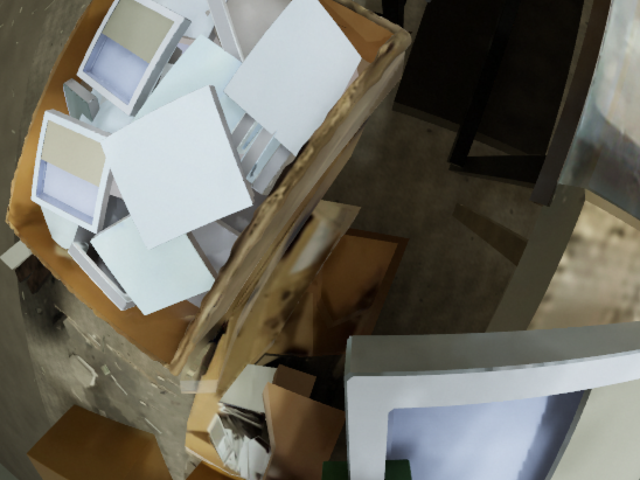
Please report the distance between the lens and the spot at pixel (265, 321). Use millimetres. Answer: Approx. 916 mm
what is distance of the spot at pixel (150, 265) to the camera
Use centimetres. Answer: Approx. 37.2 cm
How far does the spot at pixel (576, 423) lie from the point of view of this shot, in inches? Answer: Approx. 2.4 in
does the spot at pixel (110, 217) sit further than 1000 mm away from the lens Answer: No
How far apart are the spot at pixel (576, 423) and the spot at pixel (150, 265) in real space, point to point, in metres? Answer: Approx. 0.409 m
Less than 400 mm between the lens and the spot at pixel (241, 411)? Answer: No
